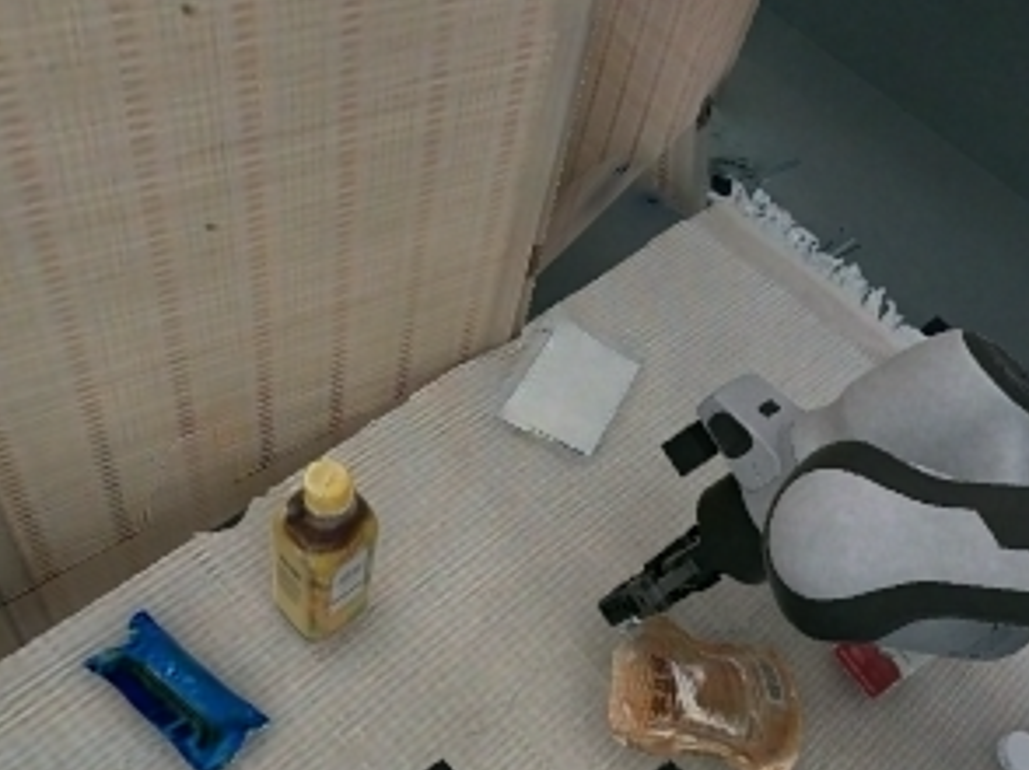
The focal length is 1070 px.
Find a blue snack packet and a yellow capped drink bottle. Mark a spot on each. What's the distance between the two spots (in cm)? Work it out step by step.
Blue snack packet: at (201, 701), depth ≈ 76.0 cm
Yellow capped drink bottle: at (320, 565), depth ≈ 71.6 cm
Difference in the image plane ≈ 14.4 cm
Depth difference = 76.0 − 71.6 = 4.4 cm
Distance = √(difference in the image plane² + depth difference²) = √(14.4² + 4.4²) = 15.1 cm
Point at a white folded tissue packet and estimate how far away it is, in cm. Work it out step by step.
Location: (589, 372)
Edge pixels: (522, 356), (612, 416)
Apparent span = √((612 − 522)² + (416 − 356)²) = 108 px
True span ≈ 10.7 cm
Depth = focal length × true span ÷ apparent span = 1070 × 10.7 ÷ 108 = 106.0 cm
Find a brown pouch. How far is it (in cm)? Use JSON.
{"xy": [691, 719], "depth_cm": 77.1}
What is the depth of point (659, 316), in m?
1.120
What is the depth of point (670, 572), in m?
0.726
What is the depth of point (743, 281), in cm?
118.0
